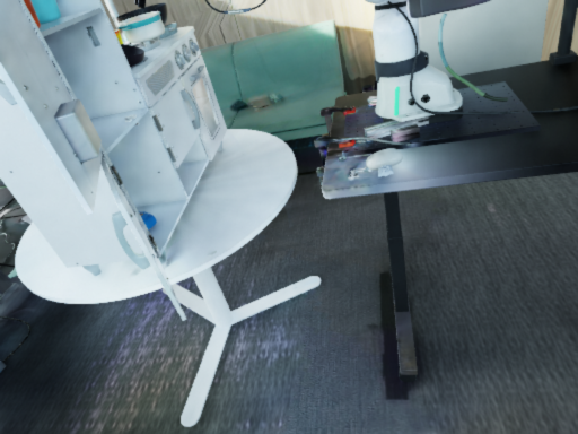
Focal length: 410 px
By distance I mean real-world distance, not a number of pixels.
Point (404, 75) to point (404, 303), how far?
88.0 centimetres
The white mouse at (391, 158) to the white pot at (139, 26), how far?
84.0 centimetres
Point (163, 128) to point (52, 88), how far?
42.1 centimetres
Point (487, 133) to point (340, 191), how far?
37.5 centimetres
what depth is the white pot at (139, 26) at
119.6 centimetres
